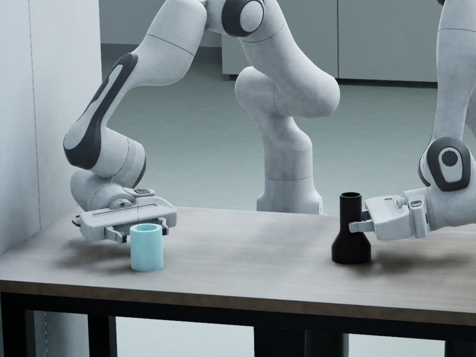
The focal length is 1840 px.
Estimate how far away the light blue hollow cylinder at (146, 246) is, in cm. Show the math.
Real size: about 9.8 cm
Edges: (145, 223), (147, 270)
Size in the image = sqrt((147 - 145)^2 + (270 - 223)^2) = 47 px
Depth = focal length * real size / size in the image = 1840 * 9.8 / 47 = 383.7 cm
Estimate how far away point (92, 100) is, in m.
3.787
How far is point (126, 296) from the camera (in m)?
3.531
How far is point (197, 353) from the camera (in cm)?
536.6
